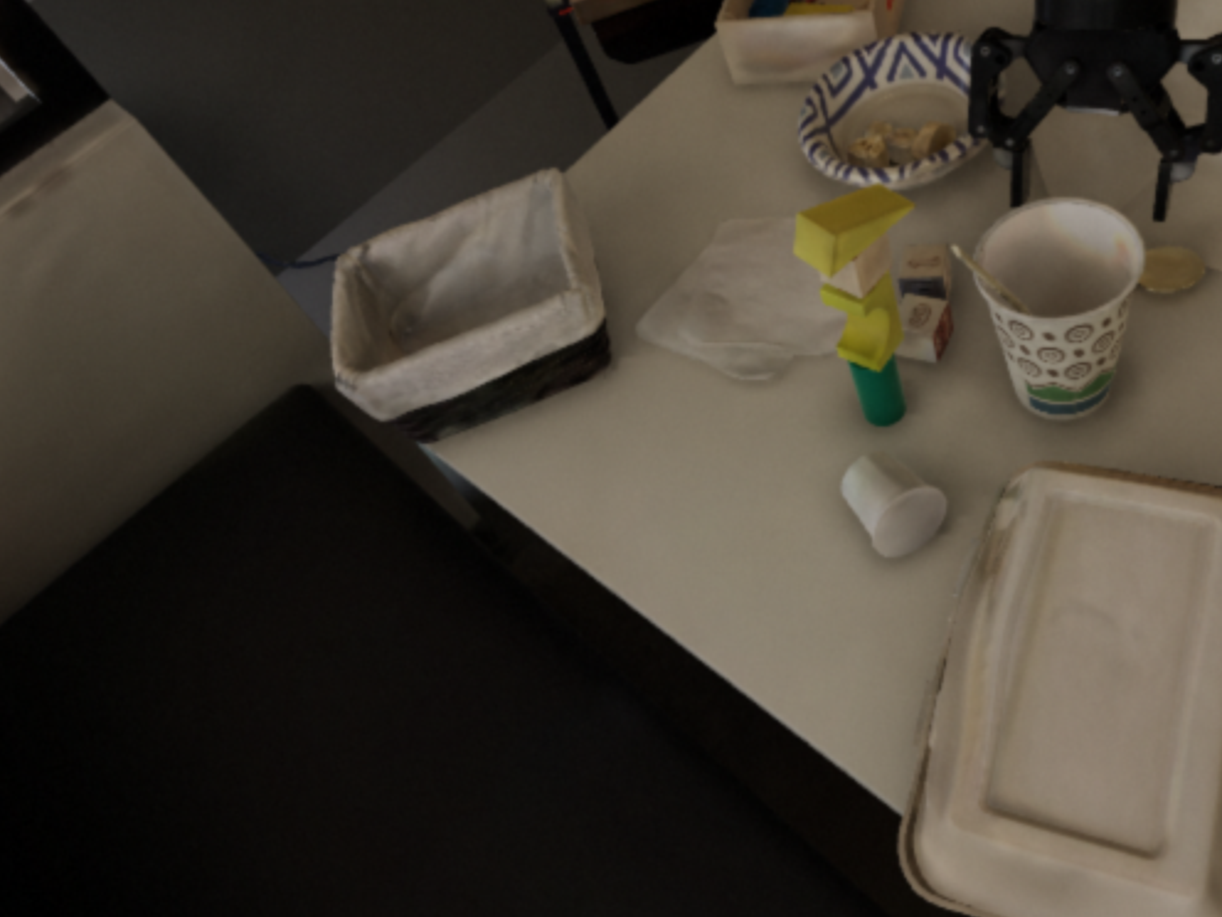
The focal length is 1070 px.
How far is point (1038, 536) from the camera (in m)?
0.53
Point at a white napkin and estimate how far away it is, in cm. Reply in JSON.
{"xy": [742, 363], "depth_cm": 73.5}
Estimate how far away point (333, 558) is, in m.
1.07
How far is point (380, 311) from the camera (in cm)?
79.9
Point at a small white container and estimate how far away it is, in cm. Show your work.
Location: (922, 509)
Edges: (852, 464), (927, 539)
Apparent span = sqrt((927 - 852)^2 + (539 - 464)^2) = 106 px
Physical span: about 6.1 cm
Depth = focal length * physical span / apparent span = 1070 * 6.1 / 106 = 61.6 cm
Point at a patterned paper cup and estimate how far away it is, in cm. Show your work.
Location: (1092, 267)
Edges: (1020, 401), (1076, 197)
Apparent span = sqrt((1076 - 1020)^2 + (401 - 197)^2) = 212 px
Physical span: about 12.7 cm
Depth = focal length * physical span / apparent span = 1070 * 12.7 / 212 = 64.1 cm
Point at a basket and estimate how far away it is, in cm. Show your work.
Location: (444, 366)
Edges: (332, 368), (596, 264)
Apparent span = sqrt((596 - 332)^2 + (368 - 264)^2) = 284 px
Physical span: about 18.6 cm
Depth = focal length * physical span / apparent span = 1070 * 18.6 / 284 = 70.1 cm
